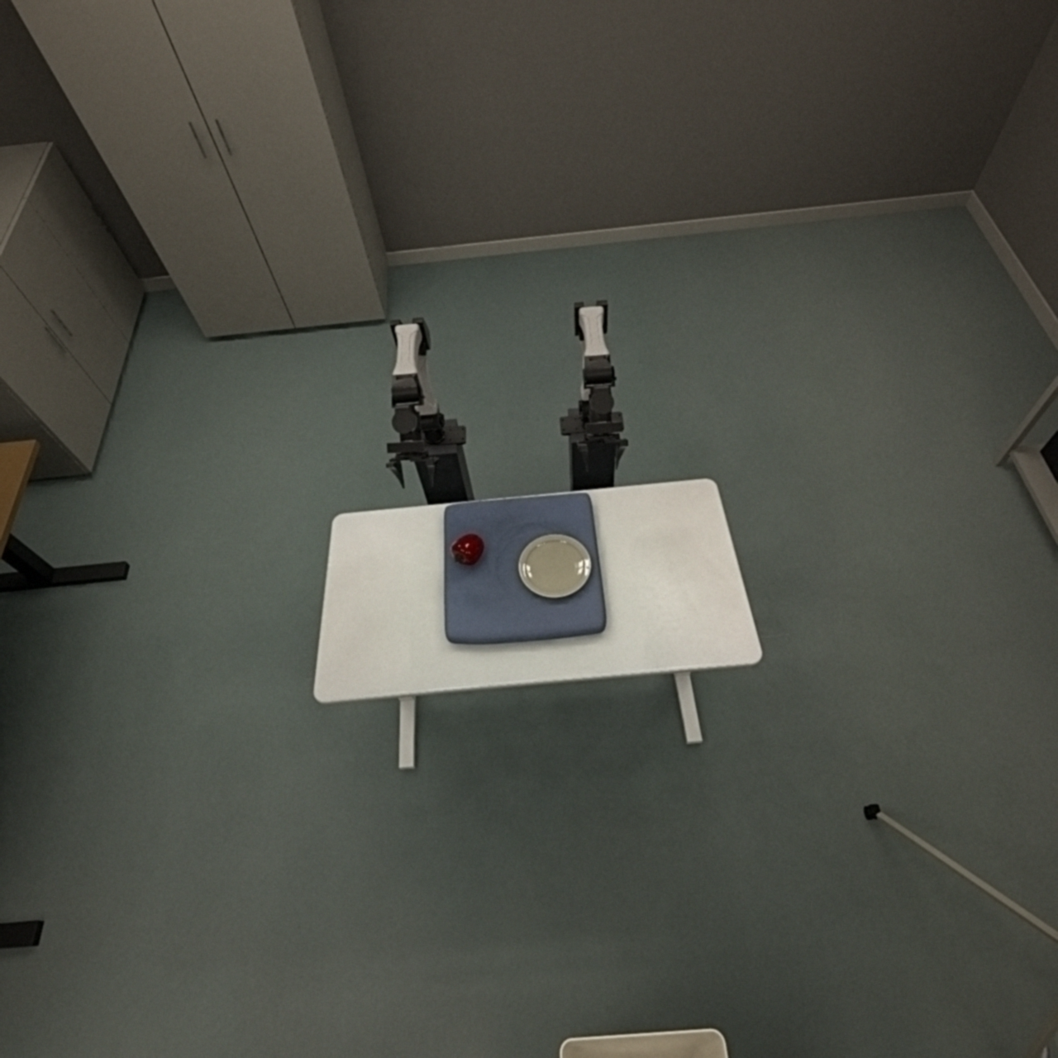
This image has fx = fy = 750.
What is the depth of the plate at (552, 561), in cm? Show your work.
Actual span ≈ 19.5 cm
Opposite edges: (519, 566), (590, 566)
Span in pixels = 590 − 519 = 71 px
Depth = focal length × actual span ÷ span in pixels = 750 × 19.5 ÷ 71 = 206.0 cm
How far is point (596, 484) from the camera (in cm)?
252.9
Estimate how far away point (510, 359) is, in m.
3.538
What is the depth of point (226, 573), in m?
3.013
